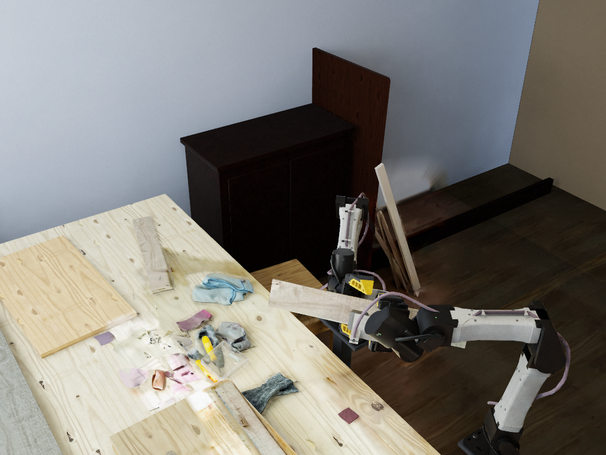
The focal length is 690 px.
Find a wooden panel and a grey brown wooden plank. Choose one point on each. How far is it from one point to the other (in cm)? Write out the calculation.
Wooden panel: pixel (73, 314), depth ≈ 209.2 cm
Grey brown wooden plank: pixel (296, 303), depth ≈ 164.7 cm
Offset in the image plane ≈ 68.8 cm
Depth offset = 209.2 - 164.7 = 44.5 cm
Straight-line distance = √(offset in the image plane² + depth offset²) = √(68.8² + 44.5²) = 81.9 cm
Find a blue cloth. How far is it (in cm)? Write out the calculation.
Pixel: (221, 291)
Opposite edges: (195, 285), (246, 293)
Size in the image = √((246 - 195)² + (293 - 285)²) = 52 px
Actual size ≈ 17.1 cm
Depth = focal length · actual size / size in the image = 690 · 17.1 / 52 = 226.9 cm
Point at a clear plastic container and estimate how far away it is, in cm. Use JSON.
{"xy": [228, 357], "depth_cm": 194.6}
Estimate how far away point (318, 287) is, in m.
2.783
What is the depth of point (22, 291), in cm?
218.4
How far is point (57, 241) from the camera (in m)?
2.424
